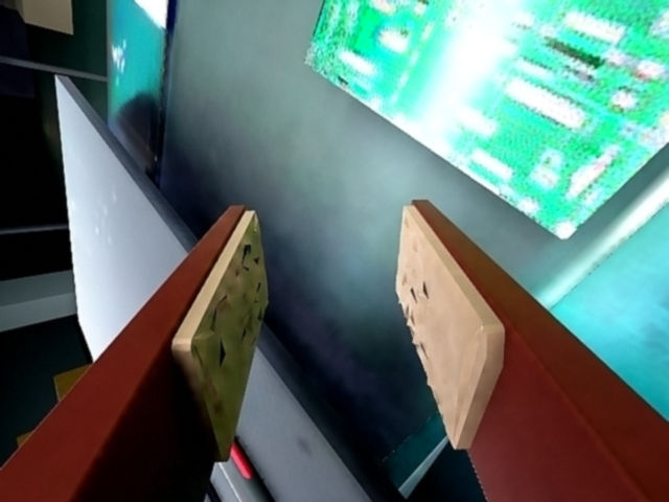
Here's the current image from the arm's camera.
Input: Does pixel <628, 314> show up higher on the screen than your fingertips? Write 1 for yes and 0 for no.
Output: 0.
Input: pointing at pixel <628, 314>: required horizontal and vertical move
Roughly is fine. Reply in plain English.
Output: Slide 11 cm right and 4 cm down.
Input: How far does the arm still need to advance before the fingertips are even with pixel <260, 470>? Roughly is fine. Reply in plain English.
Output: That'd be 2 cm.
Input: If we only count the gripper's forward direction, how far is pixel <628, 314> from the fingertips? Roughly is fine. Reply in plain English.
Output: About 2 cm along the axis.
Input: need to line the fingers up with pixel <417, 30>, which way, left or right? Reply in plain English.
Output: Confirmed: right.
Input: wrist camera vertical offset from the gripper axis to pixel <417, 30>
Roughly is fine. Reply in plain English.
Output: I'd say 5 cm up.
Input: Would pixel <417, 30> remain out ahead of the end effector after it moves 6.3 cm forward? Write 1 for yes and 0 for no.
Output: 1
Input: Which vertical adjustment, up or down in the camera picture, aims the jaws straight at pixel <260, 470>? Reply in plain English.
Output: Nudge it down.
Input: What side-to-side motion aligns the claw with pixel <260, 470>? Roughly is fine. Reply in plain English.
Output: About 3 cm left, I think.
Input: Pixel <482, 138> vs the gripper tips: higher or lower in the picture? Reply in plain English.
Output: In the picture, pixel <482, 138> appears higher than the gripper tips.
